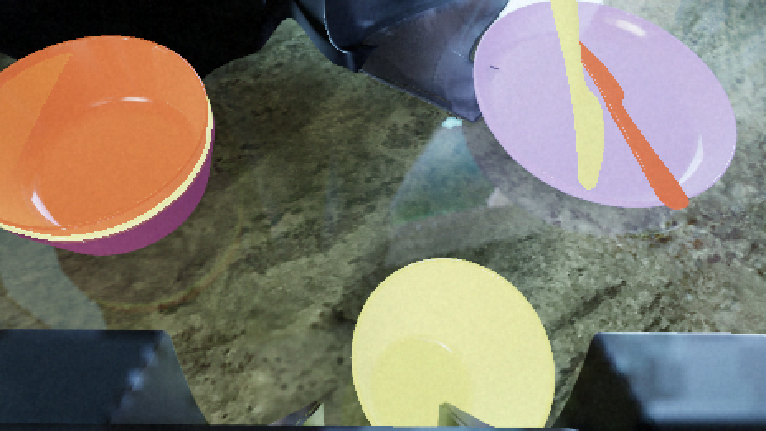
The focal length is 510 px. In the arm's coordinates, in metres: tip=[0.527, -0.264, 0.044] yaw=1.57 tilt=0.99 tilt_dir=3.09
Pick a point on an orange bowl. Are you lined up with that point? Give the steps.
Orange bowl: pixel (32, 136)
Where the gripper would land, going straight down: (373, 425)
Error right in the image ~ -0.194 m
Error up in the image ~ 0.148 m
Image right, in the arm's axes = (cos(yaw), sin(yaw)) = (cos(1.57), sin(1.57)) = (0.001, 1.000)
Image up, in the arm's axes = (-sin(yaw), cos(yaw)) = (-1.000, 0.001)
Move = error right * image right + error up * image up = -0.194 * (0.001, 1.000) + 0.148 * (-1.000, 0.001) = (-0.148, -0.194) m
Goal = tip + move = (0.527, -0.264) + (-0.148, -0.194) = (0.379, -0.458) m
Distance to move = sqrt((-0.148)**2 + (-0.194)**2) = 0.244 m
Lined up (within 0.02 m)? 0.244 >= 0.02, so no
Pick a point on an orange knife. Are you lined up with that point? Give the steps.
Orange knife: pixel (666, 180)
Where the gripper would land, going straight down: (373, 425)
Error right in the image ~ 0.181 m
Error up in the image ~ 0.140 m
Image right, in the arm's axes = (cos(yaw), sin(yaw)) = (cos(1.57), sin(1.57)) = (0.001, 1.000)
Image up, in the arm's axes = (-sin(yaw), cos(yaw)) = (-1.000, 0.001)
Move = error right * image right + error up * image up = 0.181 * (0.001, 1.000) + 0.140 * (-1.000, 0.001) = (-0.140, 0.181) m
Goal = tip + move = (0.527, -0.264) + (-0.140, 0.181) = (0.387, -0.083) m
Distance to move = sqrt((-0.140)**2 + 0.181**2) = 0.229 m
Lined up (within 0.02 m)? 0.229 >= 0.02, so no
